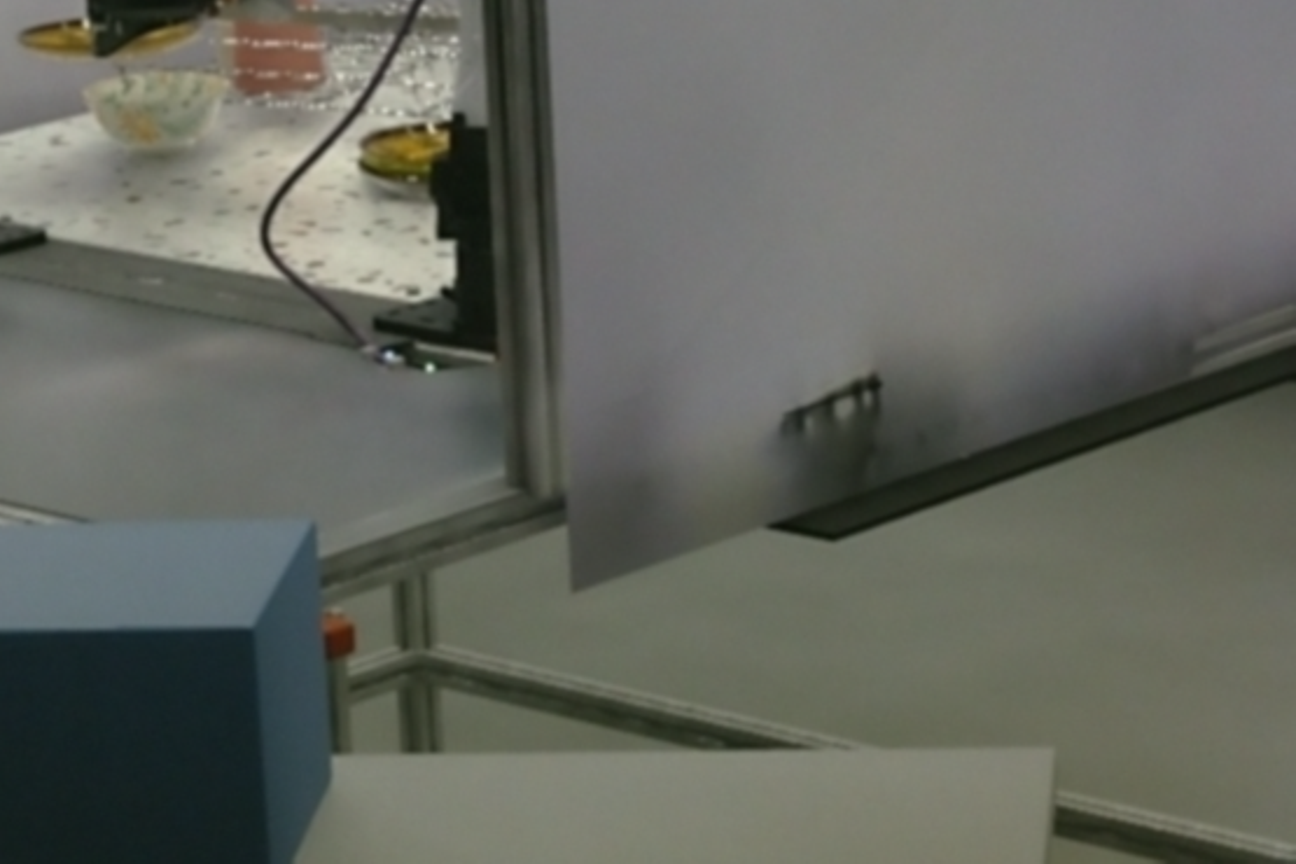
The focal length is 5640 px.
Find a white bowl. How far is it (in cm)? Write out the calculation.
Pixel: (171, 113)
Opposite edges: (93, 115), (214, 115)
Apparent span = 214 - 93 = 121 px
True span: about 9.8 cm
Distance from the camera = focal length * true span / apparent span = 5640 * 9.8 / 121 = 456.8 cm
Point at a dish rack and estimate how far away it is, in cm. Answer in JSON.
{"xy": [370, 15], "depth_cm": 455.3}
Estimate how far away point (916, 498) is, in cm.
374.9
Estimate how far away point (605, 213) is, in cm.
353.8
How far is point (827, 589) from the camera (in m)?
5.996
